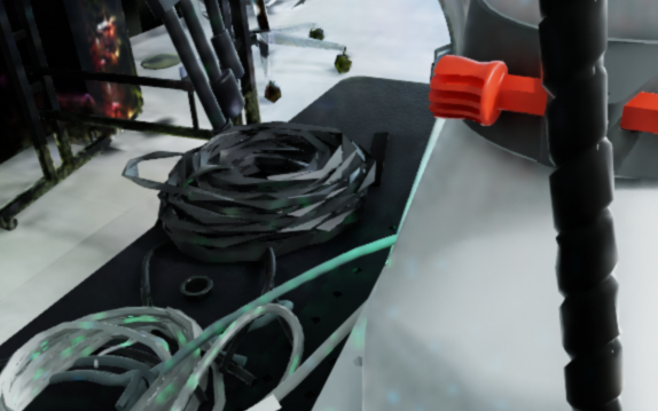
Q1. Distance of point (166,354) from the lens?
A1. 356 millimeters.

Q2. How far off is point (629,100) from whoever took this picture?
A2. 207 millimeters.

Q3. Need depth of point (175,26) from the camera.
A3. 542 millimeters.

